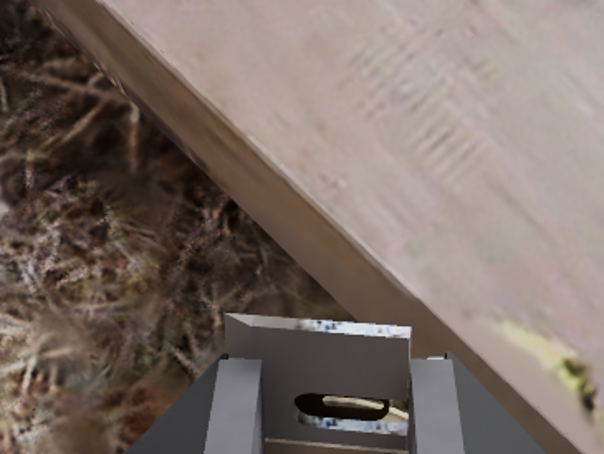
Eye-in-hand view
- depth from camera for point (302, 436)
- Roughly 17.1 centimetres
- depth from camera for point (389, 106)
- Roughly 27.9 centimetres
- depth from camera for point (285, 207)
- Roughly 29.6 centimetres
